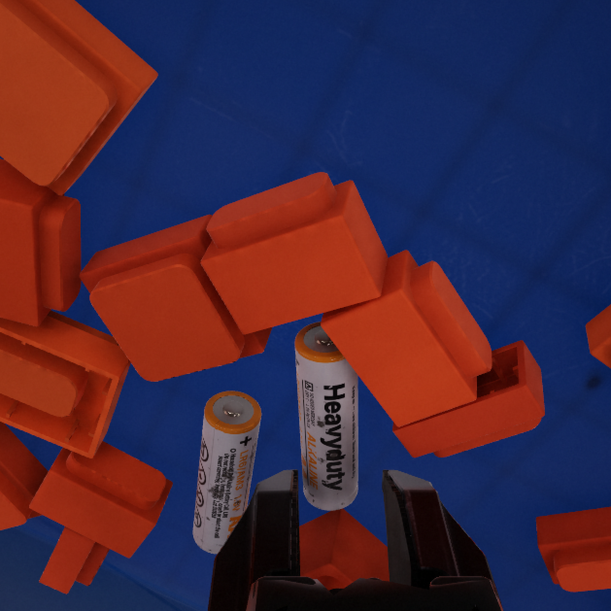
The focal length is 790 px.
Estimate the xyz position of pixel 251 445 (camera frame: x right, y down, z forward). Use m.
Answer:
(-0.013, 0.034, 0.191)

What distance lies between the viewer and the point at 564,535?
0.194 meters

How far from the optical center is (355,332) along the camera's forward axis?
159mm

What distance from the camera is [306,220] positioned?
0.489ft

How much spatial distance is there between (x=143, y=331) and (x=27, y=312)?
26mm

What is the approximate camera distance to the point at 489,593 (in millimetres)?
110

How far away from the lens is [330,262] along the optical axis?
0.494 ft

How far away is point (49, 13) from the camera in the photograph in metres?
0.138

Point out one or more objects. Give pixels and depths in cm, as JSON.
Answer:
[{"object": "small orange block", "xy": [488, 417], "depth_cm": 16.6}, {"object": "white battery", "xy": [339, 434], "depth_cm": 18.0}]

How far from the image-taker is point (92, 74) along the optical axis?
140 mm

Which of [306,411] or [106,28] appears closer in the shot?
[106,28]

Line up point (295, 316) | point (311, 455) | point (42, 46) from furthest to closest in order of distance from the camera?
point (311, 455)
point (295, 316)
point (42, 46)

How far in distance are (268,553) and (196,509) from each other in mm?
68

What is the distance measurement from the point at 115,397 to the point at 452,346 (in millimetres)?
82

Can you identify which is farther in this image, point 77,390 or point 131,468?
point 131,468

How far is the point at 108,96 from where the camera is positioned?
0.141 m

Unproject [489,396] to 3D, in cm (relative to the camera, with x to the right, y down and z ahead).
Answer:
(3.8, 1.9, 16.3)
